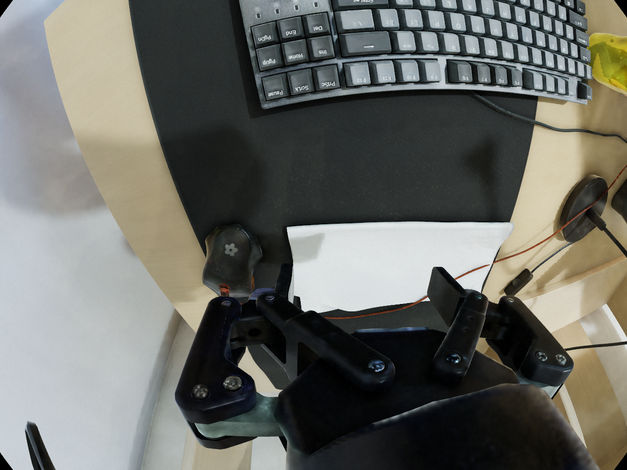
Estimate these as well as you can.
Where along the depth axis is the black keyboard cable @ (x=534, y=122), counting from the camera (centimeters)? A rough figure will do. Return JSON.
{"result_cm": 20}
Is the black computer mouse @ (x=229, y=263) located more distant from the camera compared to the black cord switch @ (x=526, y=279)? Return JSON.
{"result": false}
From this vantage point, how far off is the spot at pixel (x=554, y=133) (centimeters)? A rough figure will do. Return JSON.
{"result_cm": 21}
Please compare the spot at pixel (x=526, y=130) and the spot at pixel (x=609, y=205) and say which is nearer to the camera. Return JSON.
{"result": "spot at pixel (x=526, y=130)"}
